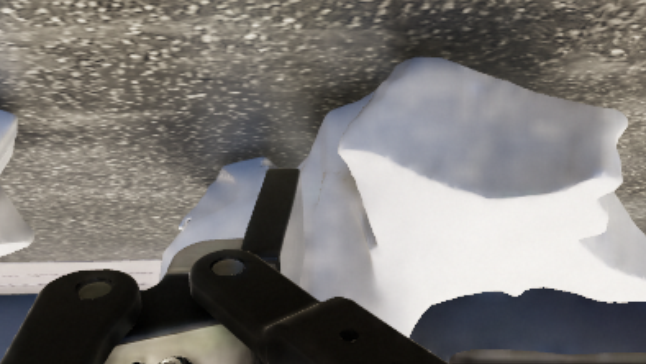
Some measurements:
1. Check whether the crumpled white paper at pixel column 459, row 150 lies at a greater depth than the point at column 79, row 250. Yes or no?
No.
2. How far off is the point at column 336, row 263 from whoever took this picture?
Around 206 millimeters.
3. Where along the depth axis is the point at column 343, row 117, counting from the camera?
Around 254 millimeters.
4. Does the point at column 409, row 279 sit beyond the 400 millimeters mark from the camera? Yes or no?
No.
